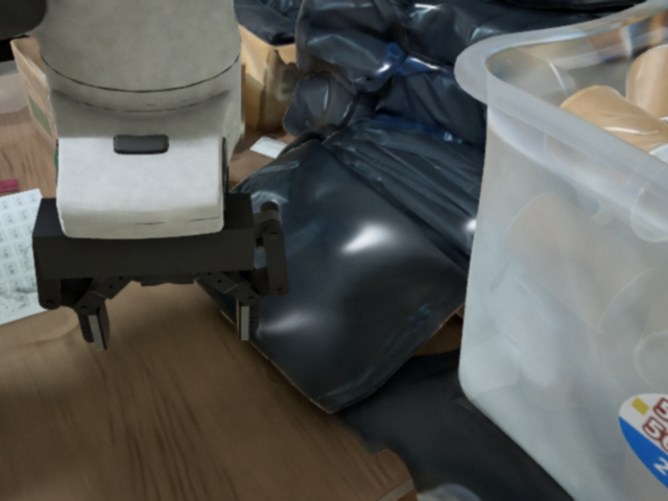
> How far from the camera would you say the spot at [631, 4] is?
614 mm.
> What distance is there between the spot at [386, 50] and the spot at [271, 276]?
407 mm.
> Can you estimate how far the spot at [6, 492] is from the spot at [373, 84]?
531 mm.
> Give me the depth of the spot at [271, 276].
388 mm.
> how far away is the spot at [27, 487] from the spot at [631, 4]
698 mm.
